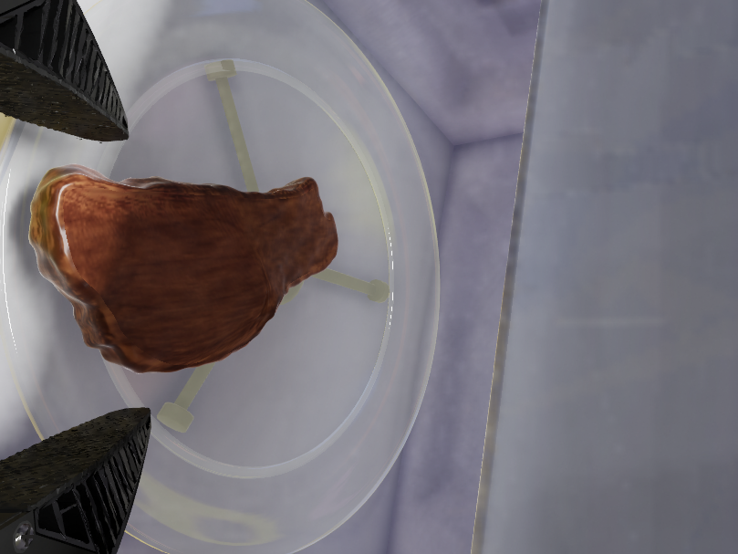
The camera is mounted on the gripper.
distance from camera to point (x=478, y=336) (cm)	36
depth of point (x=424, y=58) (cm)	35
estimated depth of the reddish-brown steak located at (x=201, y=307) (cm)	21
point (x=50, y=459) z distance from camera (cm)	14
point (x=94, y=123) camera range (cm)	17
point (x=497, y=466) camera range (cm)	6
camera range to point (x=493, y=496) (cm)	6
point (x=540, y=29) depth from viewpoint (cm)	8
